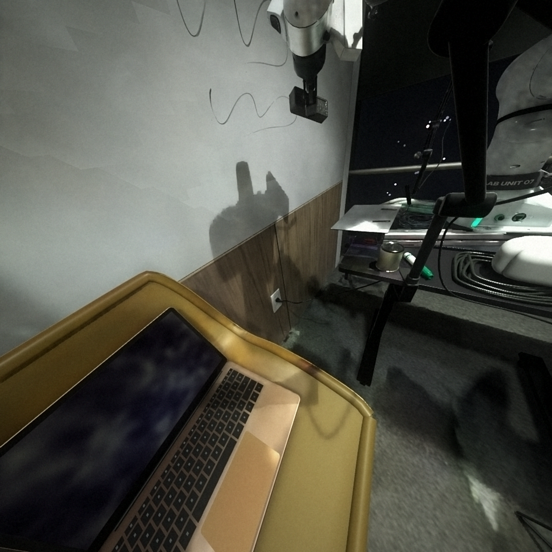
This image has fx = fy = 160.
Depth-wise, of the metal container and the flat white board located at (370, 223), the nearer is the metal container.
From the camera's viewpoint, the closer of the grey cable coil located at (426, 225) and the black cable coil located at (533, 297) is the black cable coil.
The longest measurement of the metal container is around 3.5 inches.
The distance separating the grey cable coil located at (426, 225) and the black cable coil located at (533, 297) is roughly 14.2 inches.
